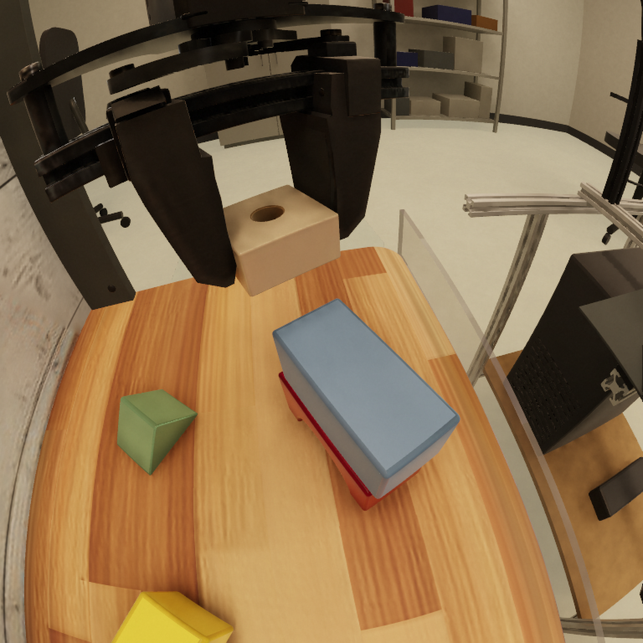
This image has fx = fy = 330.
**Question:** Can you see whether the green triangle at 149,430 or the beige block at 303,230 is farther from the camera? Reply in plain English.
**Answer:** For the green triangle at 149,430 versus the beige block at 303,230, the deeper object is the green triangle.

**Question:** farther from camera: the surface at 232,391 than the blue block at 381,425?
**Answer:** Yes

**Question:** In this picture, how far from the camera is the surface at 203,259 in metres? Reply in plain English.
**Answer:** From the lens, the surface at 203,259 is about 0.075 m away.

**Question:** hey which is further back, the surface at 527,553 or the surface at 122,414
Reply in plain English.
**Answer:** Of the surface at 527,553 and the surface at 122,414, the more distant from the viewpoint is the surface at 122,414.

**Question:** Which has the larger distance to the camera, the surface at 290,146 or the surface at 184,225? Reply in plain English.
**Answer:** Checking the surface at 290,146 against the surface at 184,225, the farther from the camera turns out to be the surface at 290,146.

